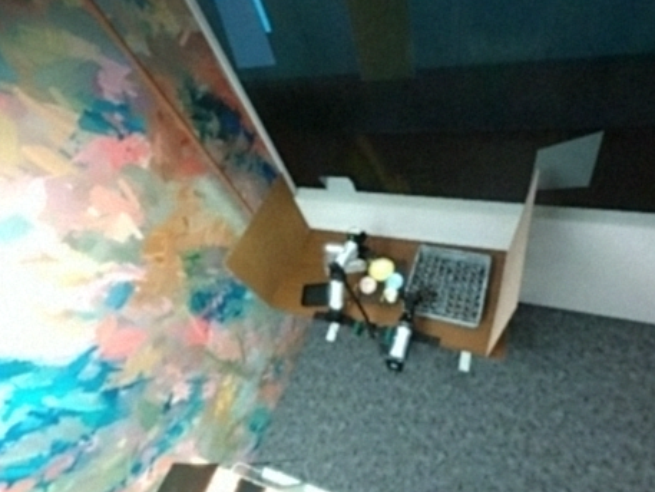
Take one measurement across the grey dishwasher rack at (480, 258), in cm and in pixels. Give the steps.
Actual size ≈ 50.3 cm
Edge pixels: (410, 278), (484, 292)
Size in pixels = √((484 − 410)² + (292 − 278)²) = 75 px
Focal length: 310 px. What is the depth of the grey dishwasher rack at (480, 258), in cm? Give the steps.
Distance from the camera = focal length × actual size ÷ size in pixels = 310 × 50.3 ÷ 75 = 207.9 cm
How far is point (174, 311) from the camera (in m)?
1.617
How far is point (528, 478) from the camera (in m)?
2.125
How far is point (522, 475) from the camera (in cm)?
213.9
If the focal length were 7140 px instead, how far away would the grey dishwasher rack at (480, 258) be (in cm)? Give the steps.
Distance from the camera = focal length × actual size ÷ size in pixels = 7140 × 50.3 ÷ 75 = 4788.6 cm
